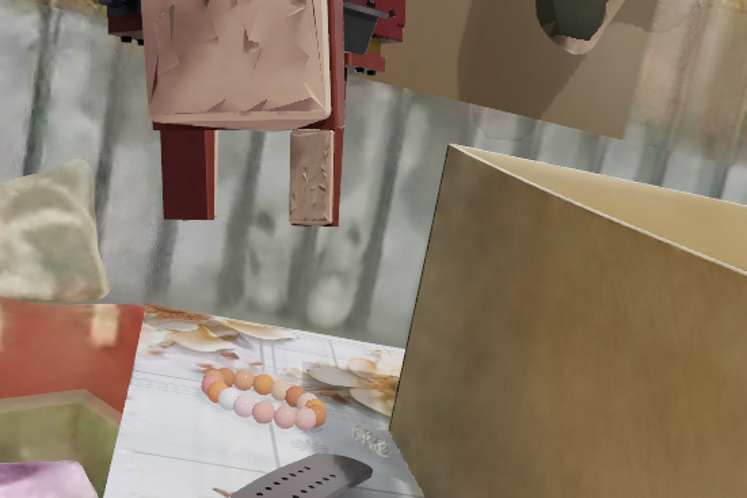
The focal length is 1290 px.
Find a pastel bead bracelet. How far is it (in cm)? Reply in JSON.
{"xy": [315, 411], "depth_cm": 51.1}
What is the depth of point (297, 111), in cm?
15.1
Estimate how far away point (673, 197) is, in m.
0.529
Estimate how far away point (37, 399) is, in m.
1.464
